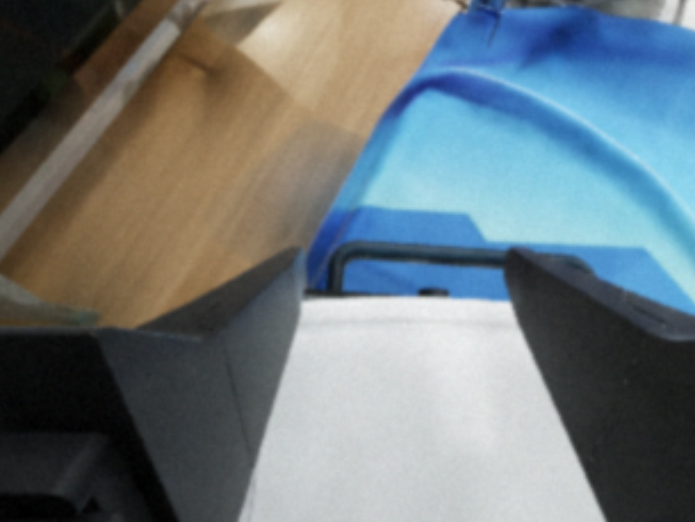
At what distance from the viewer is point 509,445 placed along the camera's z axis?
119mm

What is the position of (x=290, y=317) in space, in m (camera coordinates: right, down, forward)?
(-0.014, 0.014, 0.097)

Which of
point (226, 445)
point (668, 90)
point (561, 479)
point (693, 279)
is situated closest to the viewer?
point (226, 445)

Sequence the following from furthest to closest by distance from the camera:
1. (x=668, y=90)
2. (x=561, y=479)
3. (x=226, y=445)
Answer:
(x=668, y=90), (x=561, y=479), (x=226, y=445)

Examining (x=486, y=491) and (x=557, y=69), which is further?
(x=557, y=69)

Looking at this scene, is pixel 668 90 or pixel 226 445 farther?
pixel 668 90

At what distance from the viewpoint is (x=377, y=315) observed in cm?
13.5

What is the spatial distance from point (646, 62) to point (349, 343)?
0.462 meters

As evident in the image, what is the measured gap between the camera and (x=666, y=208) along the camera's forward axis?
326 millimetres

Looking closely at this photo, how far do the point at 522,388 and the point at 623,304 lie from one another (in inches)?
2.60

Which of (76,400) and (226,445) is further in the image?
(226,445)

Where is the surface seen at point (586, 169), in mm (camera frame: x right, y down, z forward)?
(237, -89, 351)

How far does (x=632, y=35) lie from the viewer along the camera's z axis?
1.231 feet

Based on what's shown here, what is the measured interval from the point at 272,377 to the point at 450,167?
32.6 centimetres

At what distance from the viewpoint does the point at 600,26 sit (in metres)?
0.375

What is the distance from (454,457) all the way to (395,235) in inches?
9.76

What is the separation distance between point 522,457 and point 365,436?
0.051 meters

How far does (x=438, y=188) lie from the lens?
361 millimetres

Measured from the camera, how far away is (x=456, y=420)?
122mm

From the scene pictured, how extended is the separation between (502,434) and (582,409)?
52 millimetres

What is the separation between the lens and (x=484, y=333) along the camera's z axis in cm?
13.0

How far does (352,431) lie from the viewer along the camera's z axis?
0.124m

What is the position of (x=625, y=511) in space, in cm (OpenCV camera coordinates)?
(5.1, 4.5, 6.5)
